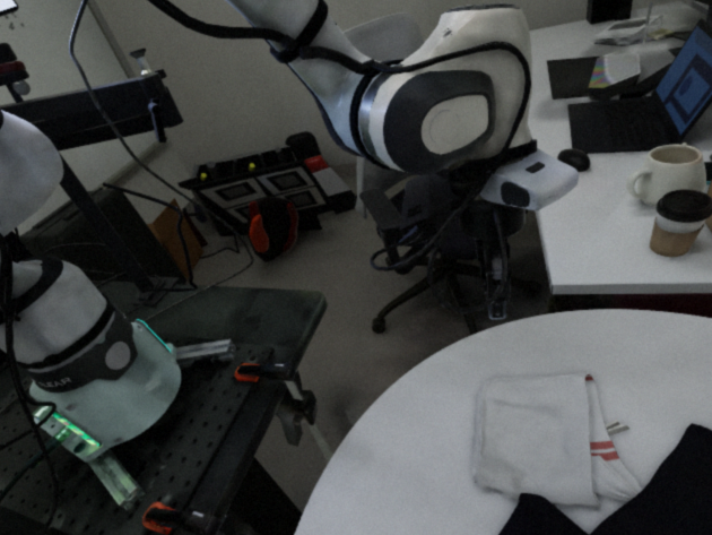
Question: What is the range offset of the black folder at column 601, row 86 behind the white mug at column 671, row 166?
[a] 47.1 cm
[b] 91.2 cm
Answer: a

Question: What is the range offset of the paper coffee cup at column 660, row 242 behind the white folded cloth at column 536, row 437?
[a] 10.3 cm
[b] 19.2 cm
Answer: b

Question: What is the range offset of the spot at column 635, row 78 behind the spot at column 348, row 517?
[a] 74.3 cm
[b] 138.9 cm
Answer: a

